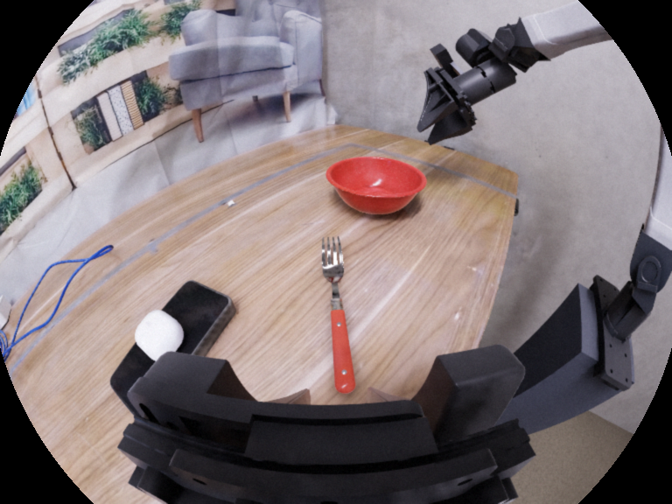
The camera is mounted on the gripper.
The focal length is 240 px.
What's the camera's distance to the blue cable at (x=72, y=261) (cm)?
27.5
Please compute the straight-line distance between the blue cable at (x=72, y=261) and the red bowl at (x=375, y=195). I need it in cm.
59.7
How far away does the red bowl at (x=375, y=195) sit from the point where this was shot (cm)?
31.1
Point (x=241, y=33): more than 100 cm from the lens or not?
No
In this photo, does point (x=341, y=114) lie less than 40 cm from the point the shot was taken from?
No
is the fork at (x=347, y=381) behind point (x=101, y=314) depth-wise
No
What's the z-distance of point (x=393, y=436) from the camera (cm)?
2.9
